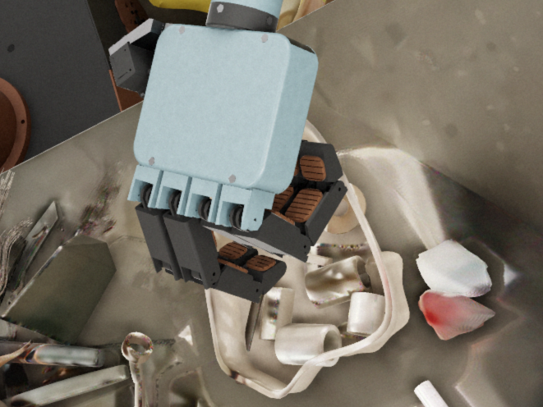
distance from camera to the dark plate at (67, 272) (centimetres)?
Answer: 74.6
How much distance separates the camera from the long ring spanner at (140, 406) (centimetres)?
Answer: 75.6
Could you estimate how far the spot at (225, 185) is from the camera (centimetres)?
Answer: 58.8
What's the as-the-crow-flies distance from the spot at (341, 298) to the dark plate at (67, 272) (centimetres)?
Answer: 19.9
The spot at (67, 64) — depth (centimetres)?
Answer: 151.3
